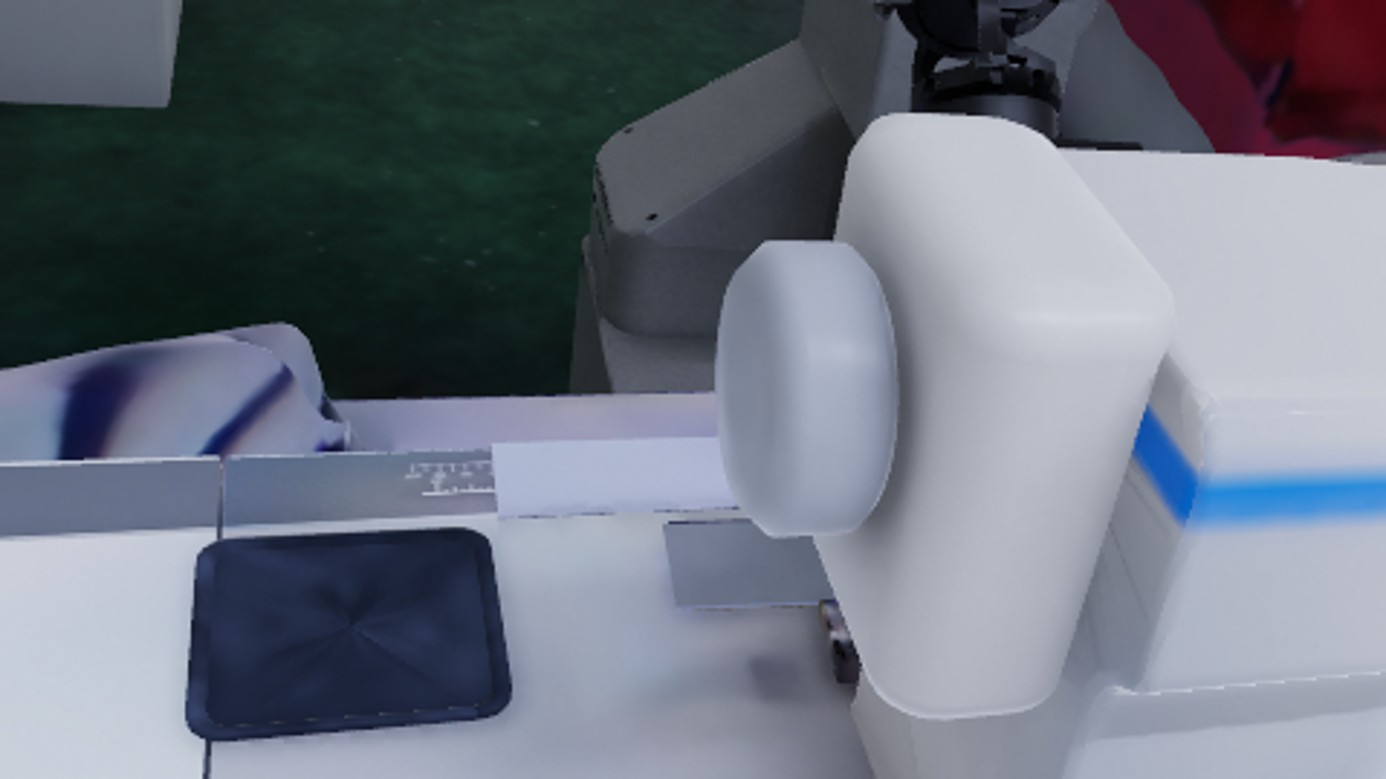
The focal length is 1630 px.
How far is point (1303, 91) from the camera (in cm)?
218.9
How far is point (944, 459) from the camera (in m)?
0.36
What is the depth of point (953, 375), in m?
0.35
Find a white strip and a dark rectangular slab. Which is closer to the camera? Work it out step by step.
White strip: at (623, 470), depth ~ 65.2 cm
Dark rectangular slab: at (377, 655), depth ~ 54.4 cm
Compare the depths: 54.4 < 65.2
Closer: dark rectangular slab
